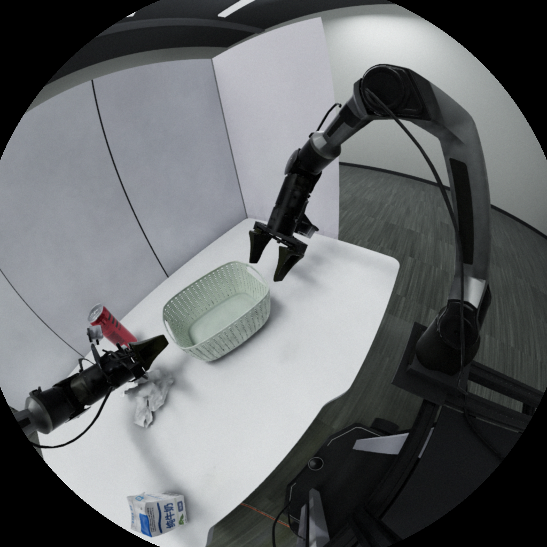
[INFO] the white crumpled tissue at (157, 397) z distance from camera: 0.305m
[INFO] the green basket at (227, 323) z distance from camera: 0.444m
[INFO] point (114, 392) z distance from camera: 0.327m
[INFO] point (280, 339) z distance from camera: 0.401m
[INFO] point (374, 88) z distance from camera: 0.129m
